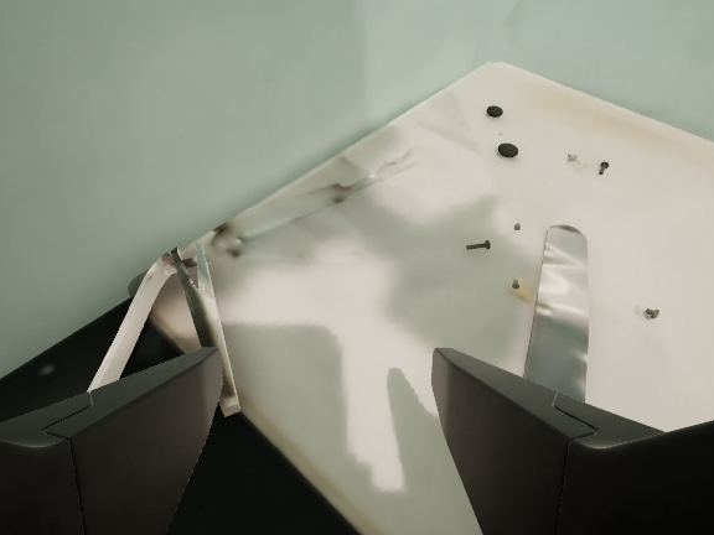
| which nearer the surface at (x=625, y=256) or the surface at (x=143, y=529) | the surface at (x=143, y=529) |
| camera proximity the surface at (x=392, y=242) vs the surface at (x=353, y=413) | the surface at (x=353, y=413) |
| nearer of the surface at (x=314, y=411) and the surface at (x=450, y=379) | the surface at (x=450, y=379) |
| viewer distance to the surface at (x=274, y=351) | 15 centimetres |
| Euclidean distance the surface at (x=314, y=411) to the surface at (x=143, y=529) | 7 centimetres |
